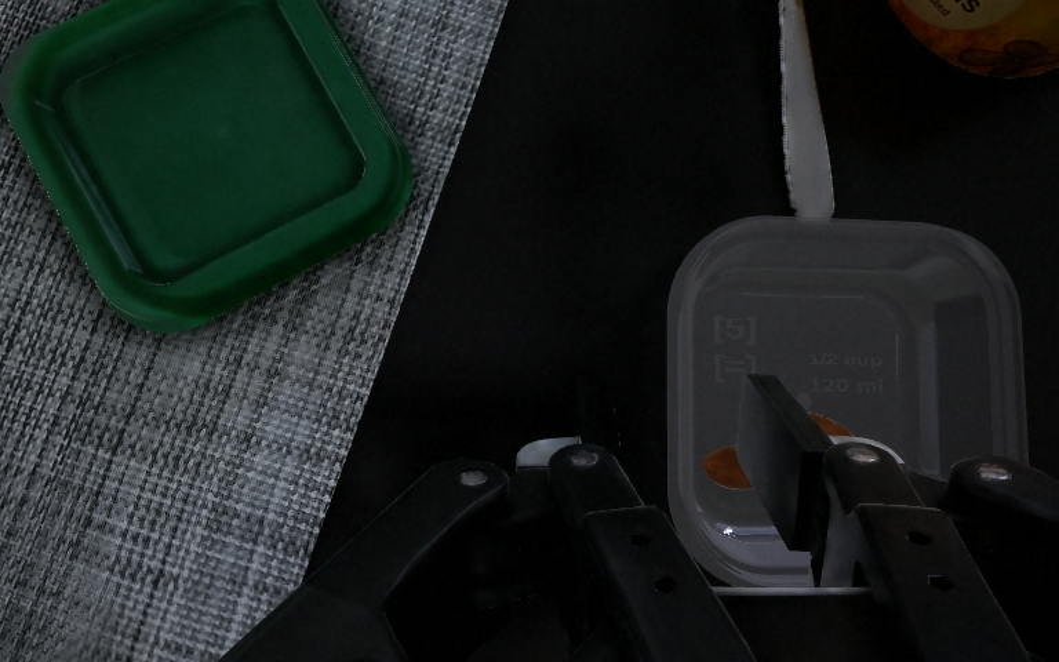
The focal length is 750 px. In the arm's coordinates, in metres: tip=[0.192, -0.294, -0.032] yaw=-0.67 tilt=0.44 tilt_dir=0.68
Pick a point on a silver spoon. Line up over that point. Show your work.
Silver spoon: pixel (812, 159)
Where the gripper would land: (631, 414)
Gap right in the image ≈ 0.054 m
Gap up in the image ≈ 0.073 m
Image right, in the arm's axes = (cos(yaw), sin(yaw)) = (cos(-0.67), sin(-0.67)) = (0.784, -0.621)
Image up, in the arm's axes = (-sin(yaw), cos(yaw)) = (0.621, 0.784)
Move = gap right × image right + gap up × image up = 0.054 × (0.784, -0.621) + 0.073 × (0.621, 0.784) = (0.088, 0.024) m
New position = tip + move = (0.192, -0.294) + (0.088, 0.024) = (0.280, -0.270) m
Length of the move = √(0.088² + 0.024²) = 0.091 m
Lined up before the move (within 0.02 m)? 0.091 ≥ 0.02, so no
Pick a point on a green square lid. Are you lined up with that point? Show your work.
Green square lid: pixel (179, 138)
Where the gripper would land: (631, 414)
Gap right in the image ≈ -0.124 m
Gap up in the image ≈ 0.075 m
Image right, in the arm's axes = (cos(yaw), sin(yaw)) = (cos(-0.67), sin(-0.67)) = (0.784, -0.621)
Image up, in the arm's axes = (-sin(yaw), cos(yaw)) = (0.621, 0.784)
Move = gap right × image right + gap up × image up = -0.124 × (0.784, -0.621) + 0.075 × (0.621, 0.784) = (-0.051, 0.136) m
New position = tip + move = (0.192, -0.294) + (-0.051, 0.136) = (0.141, -0.158) m
Length of the move = √((-0.051)² + 0.136²) = 0.145 m
Lined up (within 0.02 m)? 0.145 ≥ 0.02, so no
